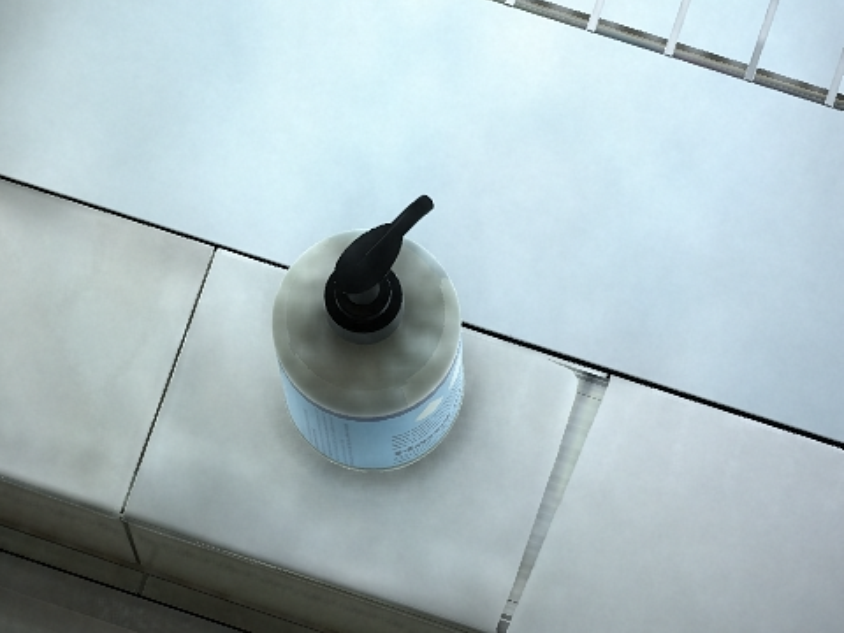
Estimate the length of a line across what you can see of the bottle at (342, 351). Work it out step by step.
Physical span ~ 6.5 cm
Opposite edges: (276, 355), (462, 344)
Span in pixels = sqrt((462 - 276)**2 + (355 - 344)**2) = 186 px
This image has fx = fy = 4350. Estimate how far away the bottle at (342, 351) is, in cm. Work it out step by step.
Depth = focal length * physical span / span in pixels = 4350 * 6.5 / 186 = 152.0 cm
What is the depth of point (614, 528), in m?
1.612
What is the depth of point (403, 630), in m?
1.645
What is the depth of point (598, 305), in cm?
163.2
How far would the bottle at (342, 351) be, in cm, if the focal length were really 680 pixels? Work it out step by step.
Depth = focal length * physical span / span in pixels = 680 * 6.5 / 186 = 23.8 cm
